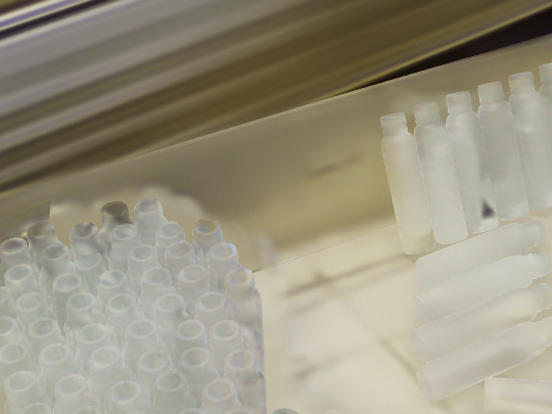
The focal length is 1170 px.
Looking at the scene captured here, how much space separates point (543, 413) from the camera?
0.46 m

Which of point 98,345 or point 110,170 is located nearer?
point 98,345

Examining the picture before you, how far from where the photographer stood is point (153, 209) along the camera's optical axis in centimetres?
48.6

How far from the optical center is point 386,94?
52.9cm

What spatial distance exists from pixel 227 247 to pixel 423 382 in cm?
9.7

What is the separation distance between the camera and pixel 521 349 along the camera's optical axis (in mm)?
482

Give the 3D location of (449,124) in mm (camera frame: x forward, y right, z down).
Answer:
(540, 79, -38)

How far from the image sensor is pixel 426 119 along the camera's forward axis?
20.92 inches

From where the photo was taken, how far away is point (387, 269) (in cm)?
54.1

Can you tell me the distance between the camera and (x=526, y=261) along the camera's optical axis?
1.706 feet

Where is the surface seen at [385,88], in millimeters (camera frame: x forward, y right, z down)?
(528, 49, -53)

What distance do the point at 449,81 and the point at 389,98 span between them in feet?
0.10

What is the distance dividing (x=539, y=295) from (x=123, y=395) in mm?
195

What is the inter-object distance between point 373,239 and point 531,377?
108mm

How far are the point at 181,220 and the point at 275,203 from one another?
4.6 cm

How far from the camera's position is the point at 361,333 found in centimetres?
50.9

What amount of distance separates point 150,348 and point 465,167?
0.624ft

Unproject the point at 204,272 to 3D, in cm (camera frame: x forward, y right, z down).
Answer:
(44.8, -2.7, 2.5)

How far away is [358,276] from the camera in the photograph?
0.54m
